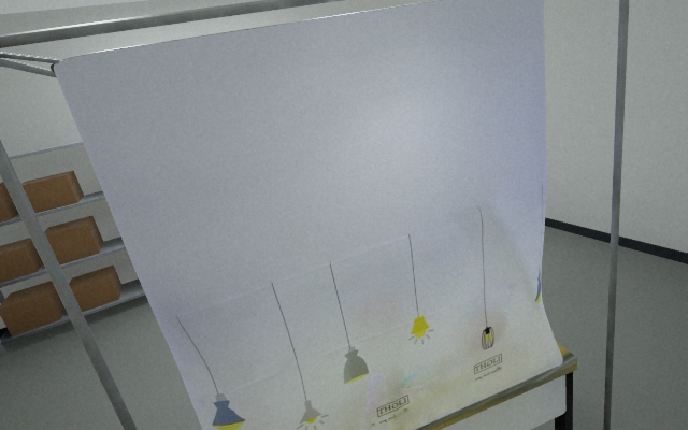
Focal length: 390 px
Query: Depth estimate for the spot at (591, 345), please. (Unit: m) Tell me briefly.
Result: The spot at (591, 345) sits about 2.2 m away.
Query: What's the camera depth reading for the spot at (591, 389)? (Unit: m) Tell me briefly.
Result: I'd estimate 2.0 m.
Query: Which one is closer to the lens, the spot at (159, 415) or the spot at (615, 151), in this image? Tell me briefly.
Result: Should be the spot at (615, 151).
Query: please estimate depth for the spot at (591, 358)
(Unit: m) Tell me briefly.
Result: That's 2.2 m.
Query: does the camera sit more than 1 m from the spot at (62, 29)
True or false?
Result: false
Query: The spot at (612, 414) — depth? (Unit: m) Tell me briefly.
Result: It's about 1.8 m away.
